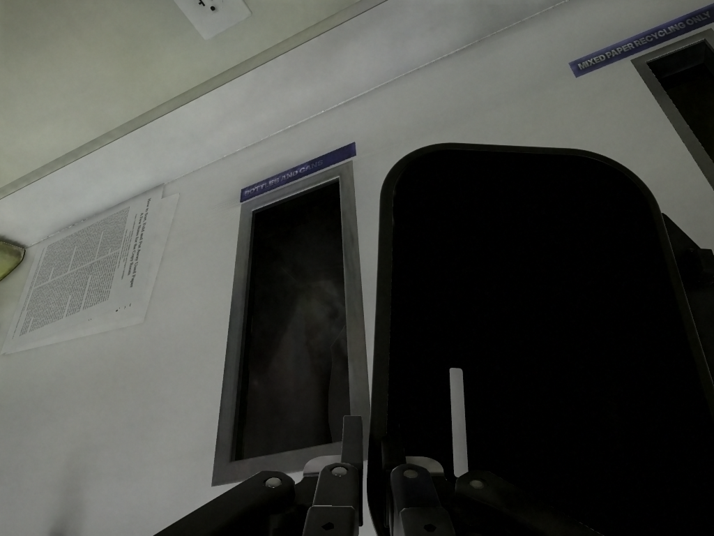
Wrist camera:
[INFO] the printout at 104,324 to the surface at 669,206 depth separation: 26cm.
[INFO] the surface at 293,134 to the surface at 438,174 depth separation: 43cm.
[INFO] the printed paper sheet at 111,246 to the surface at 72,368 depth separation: 10cm.
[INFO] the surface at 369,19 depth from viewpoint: 58cm.
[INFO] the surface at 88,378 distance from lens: 61cm.
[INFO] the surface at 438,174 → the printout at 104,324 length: 57cm.
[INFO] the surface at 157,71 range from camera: 65cm.
